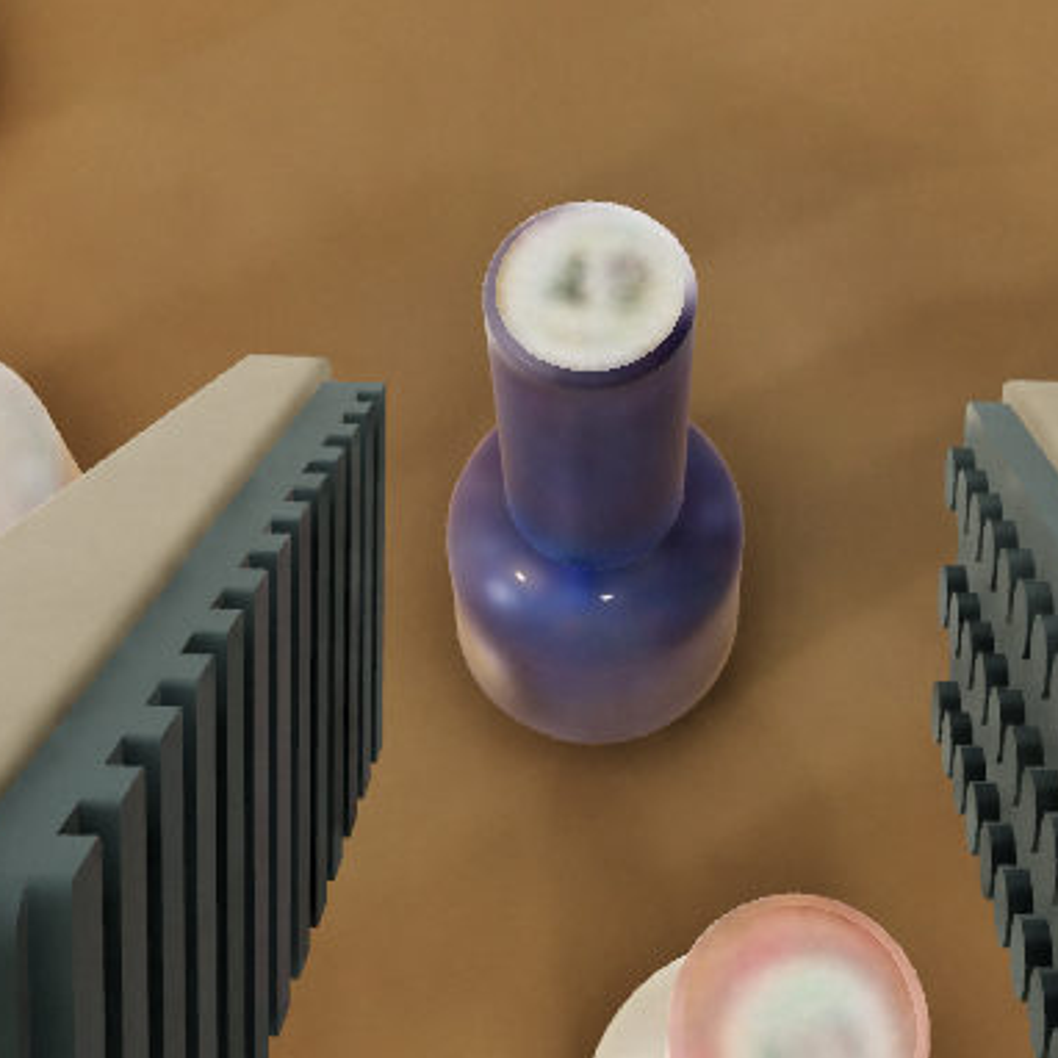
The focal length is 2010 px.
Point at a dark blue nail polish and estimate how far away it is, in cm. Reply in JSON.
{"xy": [583, 638], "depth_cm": 18.5}
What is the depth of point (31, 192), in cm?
24.0
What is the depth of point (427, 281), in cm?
23.6
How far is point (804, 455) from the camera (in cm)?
22.7
